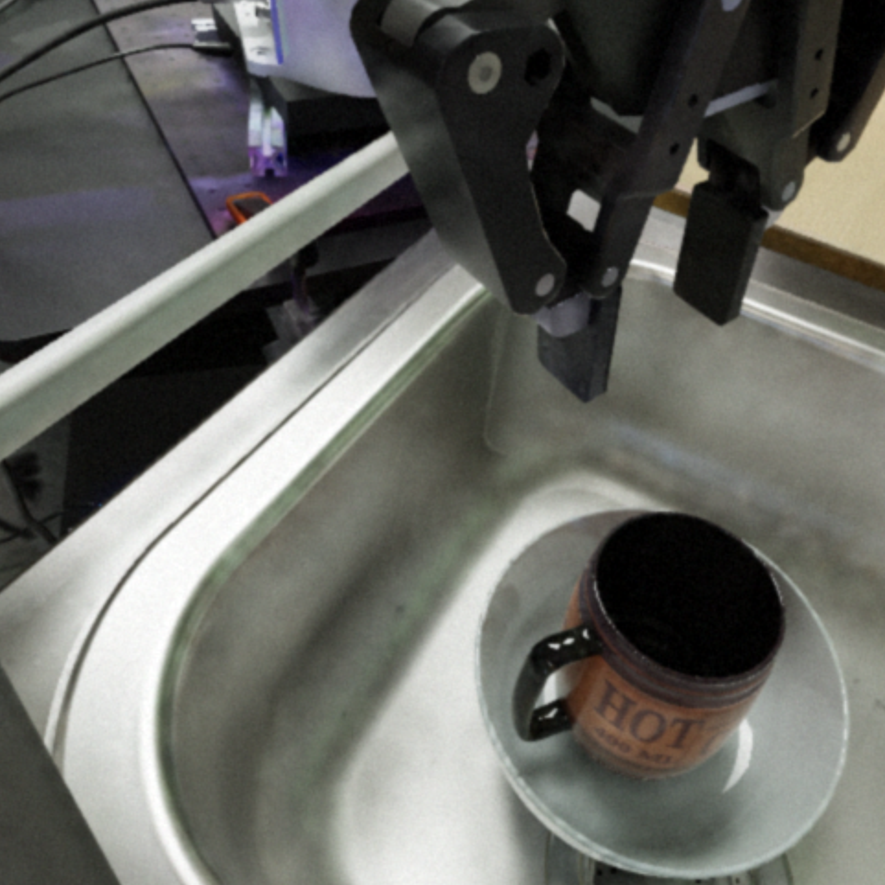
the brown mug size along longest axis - 13 cm
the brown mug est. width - 9 cm
